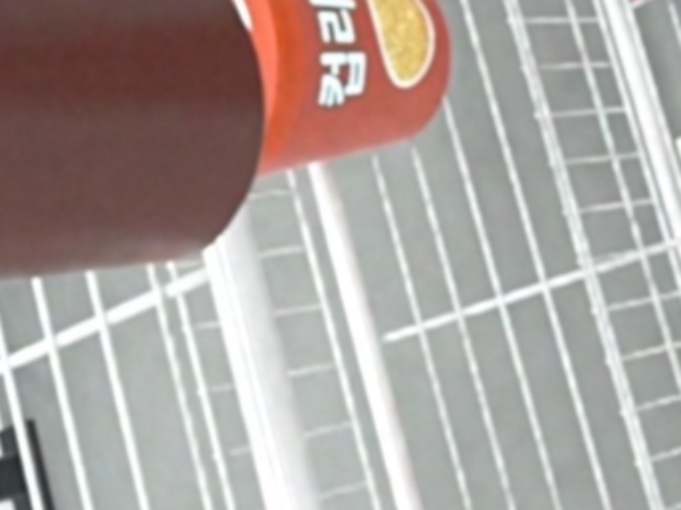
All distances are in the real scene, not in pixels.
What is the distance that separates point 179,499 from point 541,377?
0.445 meters

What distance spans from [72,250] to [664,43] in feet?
2.438

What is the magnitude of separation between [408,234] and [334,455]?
0.654ft

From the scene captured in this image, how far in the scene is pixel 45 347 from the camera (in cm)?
34.3

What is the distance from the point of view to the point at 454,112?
1.022 metres

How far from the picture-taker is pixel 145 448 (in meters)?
1.334

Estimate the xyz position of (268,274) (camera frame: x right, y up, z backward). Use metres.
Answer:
(-0.060, -0.016, -1.183)

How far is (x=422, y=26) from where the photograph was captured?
0.579 metres

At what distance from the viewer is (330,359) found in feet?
3.738

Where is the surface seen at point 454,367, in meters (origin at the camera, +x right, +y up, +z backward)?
(0.081, -0.081, -1.046)

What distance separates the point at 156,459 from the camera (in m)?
1.323

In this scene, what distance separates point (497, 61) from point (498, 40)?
0.55 inches

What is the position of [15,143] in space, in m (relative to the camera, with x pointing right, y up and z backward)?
(-0.042, 0.015, -0.185)

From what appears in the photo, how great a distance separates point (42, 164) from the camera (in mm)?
188

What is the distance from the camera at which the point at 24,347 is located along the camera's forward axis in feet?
4.838

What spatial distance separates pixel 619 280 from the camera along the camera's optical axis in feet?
3.073
